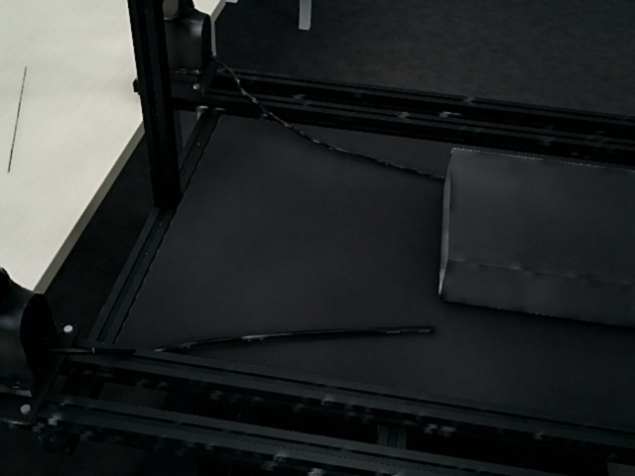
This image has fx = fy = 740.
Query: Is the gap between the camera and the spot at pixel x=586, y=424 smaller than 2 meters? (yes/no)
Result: yes
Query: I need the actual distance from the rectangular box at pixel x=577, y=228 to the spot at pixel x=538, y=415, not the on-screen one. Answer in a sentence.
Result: The actual distance between the rectangular box at pixel x=577, y=228 and the spot at pixel x=538, y=415 is close to 0.263 meters.
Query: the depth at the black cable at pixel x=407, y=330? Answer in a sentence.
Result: In camera coordinates, the black cable at pixel x=407, y=330 has a depth of 0.862 meters.
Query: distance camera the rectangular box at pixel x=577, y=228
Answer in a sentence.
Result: The rectangular box at pixel x=577, y=228 appears at a camera distance of 0.912 meters.
